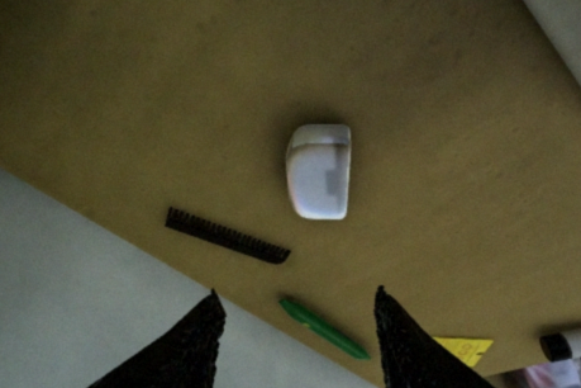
true width of the white rounded case @ [308, 156] (centimetres): 3.6
the white rounded case @ [308, 156] max extent (centimetres): 6.0
larger camera distance the green stick @ [296, 308] or the black comb @ [189, 227]: green stick
depth to the white rounded case @ [308, 156] (centimetres): 19.0
